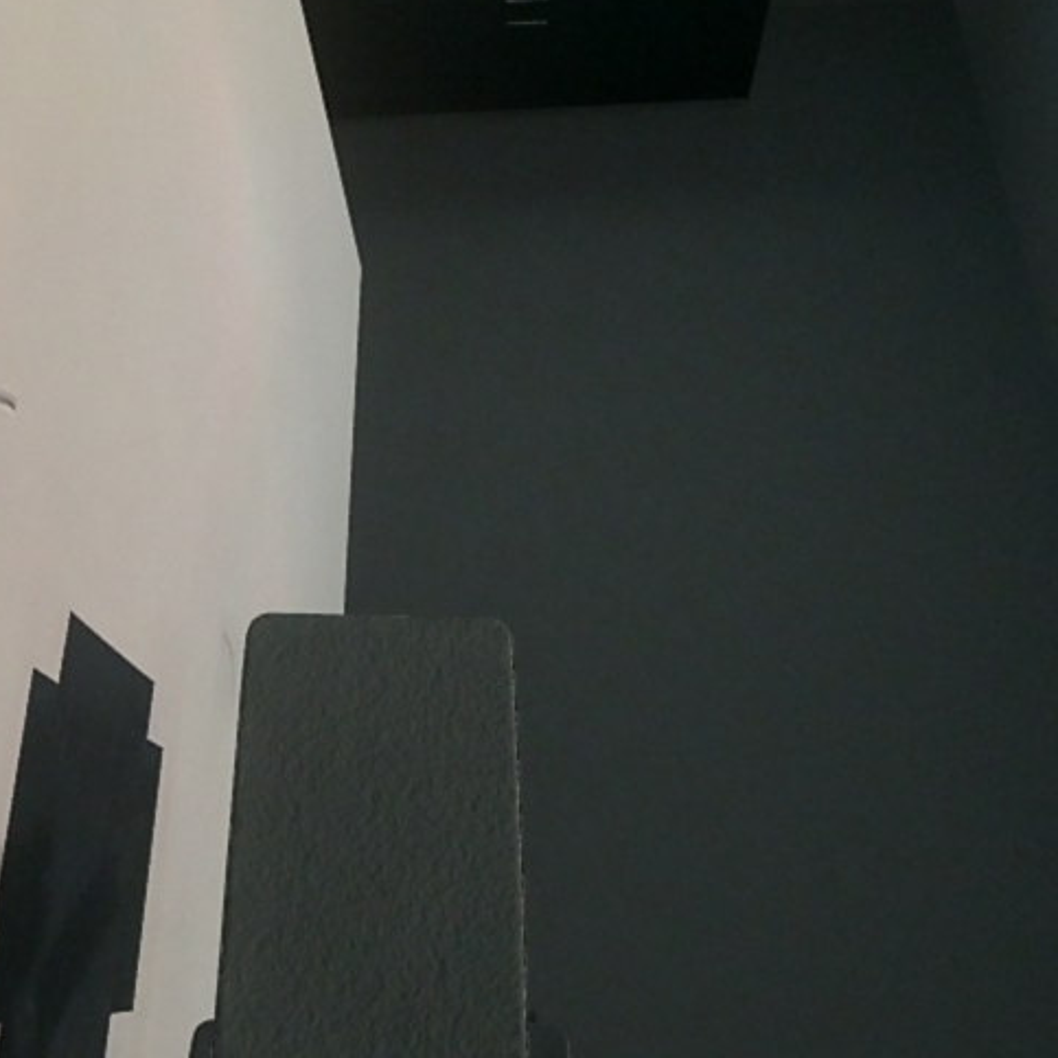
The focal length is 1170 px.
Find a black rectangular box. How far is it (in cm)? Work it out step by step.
Pixel: (428, 798)
Edge pixels: (228, 835), (522, 835)
Span in the image = 522 - 228 = 294 px
Actual span ≈ 5.1 cm
Distance from the camera = focal length * actual span / span in the image = 1170 * 5.1 / 294 = 20.3 cm
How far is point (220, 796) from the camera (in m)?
0.600
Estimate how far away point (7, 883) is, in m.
0.353
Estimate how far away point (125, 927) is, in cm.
45.6
